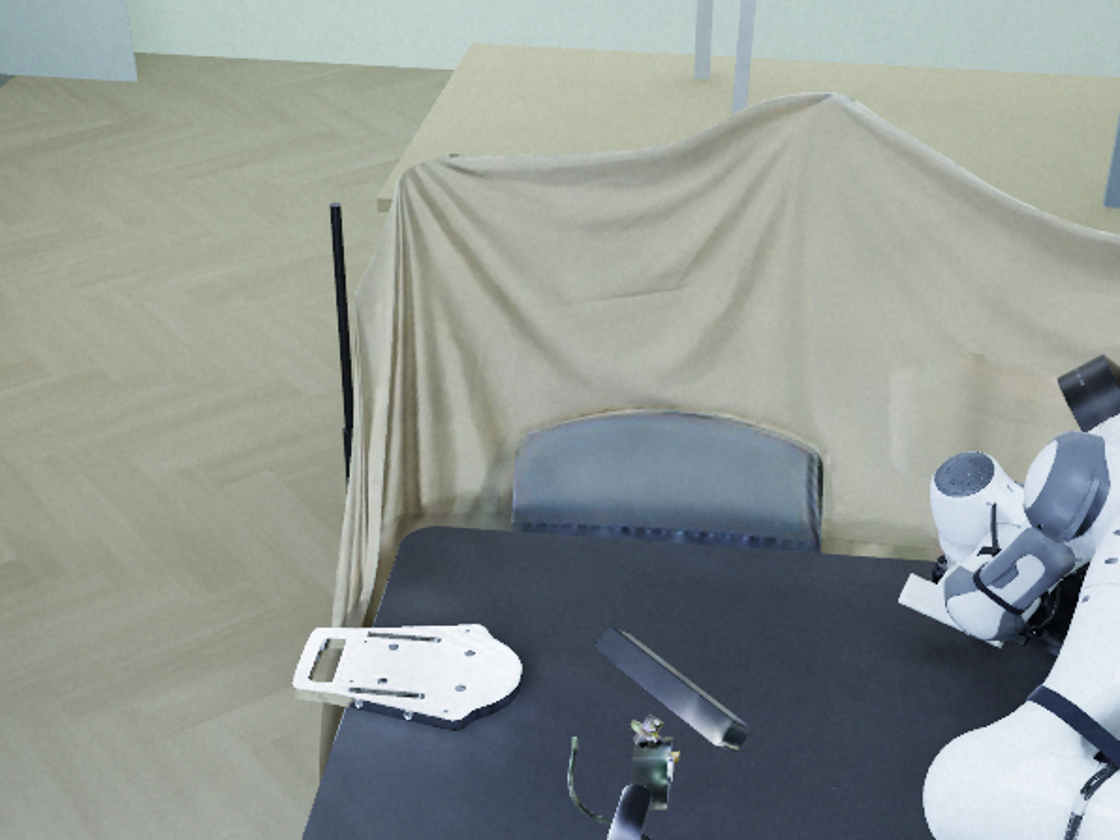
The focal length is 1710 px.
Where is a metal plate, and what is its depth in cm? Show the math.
Location: (391, 684)
Endpoints: (293, 678), (522, 678)
Span in pixels = 522 - 293 = 229 px
Real span ≈ 29.0 cm
Depth = focal length * real span / span in pixels = 1710 * 29.0 / 229 = 216.6 cm
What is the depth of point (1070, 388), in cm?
205.5
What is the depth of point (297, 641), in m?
3.44
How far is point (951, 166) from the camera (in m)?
2.26
